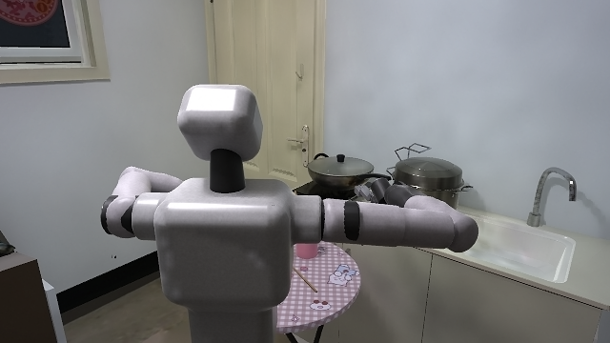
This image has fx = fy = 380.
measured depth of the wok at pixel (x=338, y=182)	180 cm
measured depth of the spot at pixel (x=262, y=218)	69 cm
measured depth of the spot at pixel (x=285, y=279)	74 cm
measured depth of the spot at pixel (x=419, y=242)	82 cm
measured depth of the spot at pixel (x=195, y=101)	72 cm
